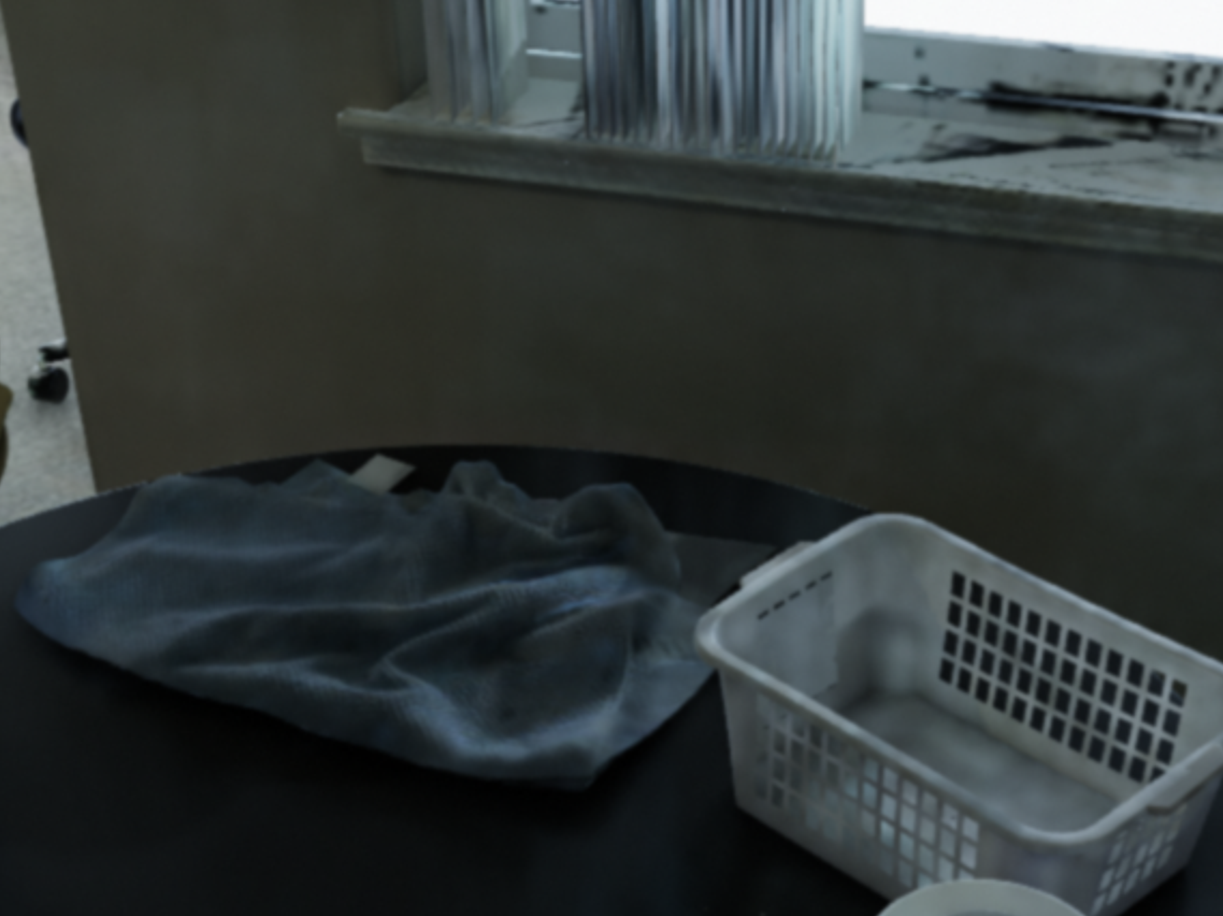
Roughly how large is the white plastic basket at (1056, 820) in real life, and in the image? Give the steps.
True size ≈ 30.4 cm
Edge pixels: (705, 613), (1192, 848)
Size in pixels = √((1192 - 705)² + (848 - 613)²) = 541 px
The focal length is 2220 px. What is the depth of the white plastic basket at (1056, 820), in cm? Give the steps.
Distance from the camera = focal length × true size / size in pixels = 2220 × 30.4 / 541 = 124.7 cm
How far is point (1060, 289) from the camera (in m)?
1.775
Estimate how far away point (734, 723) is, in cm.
128.7
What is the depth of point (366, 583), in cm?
148.7
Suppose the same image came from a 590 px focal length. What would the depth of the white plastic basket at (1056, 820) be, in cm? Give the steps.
Distance from the camera = focal length × true size / size in pixels = 590 × 30.4 / 541 = 33.2 cm
